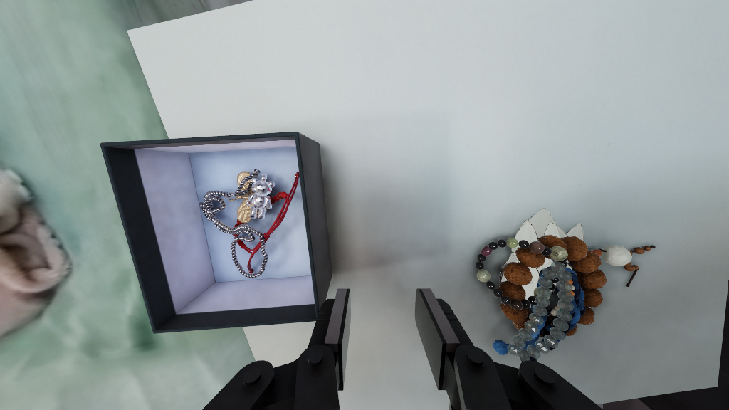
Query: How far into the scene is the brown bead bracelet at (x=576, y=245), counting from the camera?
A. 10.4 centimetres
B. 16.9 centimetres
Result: B.
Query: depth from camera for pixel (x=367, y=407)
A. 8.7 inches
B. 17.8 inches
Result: A.
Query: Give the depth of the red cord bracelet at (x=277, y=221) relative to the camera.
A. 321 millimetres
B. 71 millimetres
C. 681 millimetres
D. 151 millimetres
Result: D.
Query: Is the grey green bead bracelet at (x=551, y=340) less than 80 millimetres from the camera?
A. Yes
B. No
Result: B.
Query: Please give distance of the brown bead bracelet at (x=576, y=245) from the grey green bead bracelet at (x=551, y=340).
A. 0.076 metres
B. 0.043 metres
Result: A.
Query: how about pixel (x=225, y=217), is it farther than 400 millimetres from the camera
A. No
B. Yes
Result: A.
